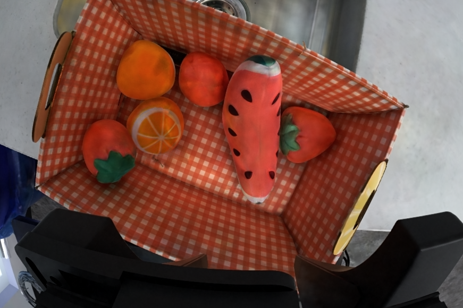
From the wrist camera view, how far is the red toy watermelon slice at (248, 113) from the fingertips? Answer in mm. 109
From the wrist camera view, how far is the toy strawberry at (303, 145) from the fingertips? Answer in mm. 113
From the wrist camera view, how far is the orange plush fruit at (145, 62) from the fingertips? Answer in mm. 169
From the wrist camera view, how far is the spot at pixel (153, 0) from the fingertips? Answer in mm. 187
From the wrist camera view, how far is the plush orange at (160, 127) from the fingertips? Answer in mm. 128
From the wrist camera view, how far is the red toy strawberry at (104, 154) from the fingertips? Answer in mm. 138
